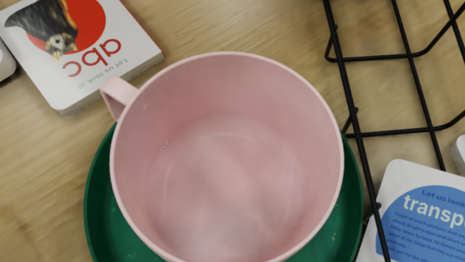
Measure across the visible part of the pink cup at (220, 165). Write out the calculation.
Real size ≈ 12.8 cm
Edges: (113, 191), (341, 136)
Apparent size = √((341 − 113)² + (191 − 136)²) = 235 px
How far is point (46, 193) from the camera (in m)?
0.33
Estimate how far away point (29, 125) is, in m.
0.35
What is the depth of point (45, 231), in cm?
32.5
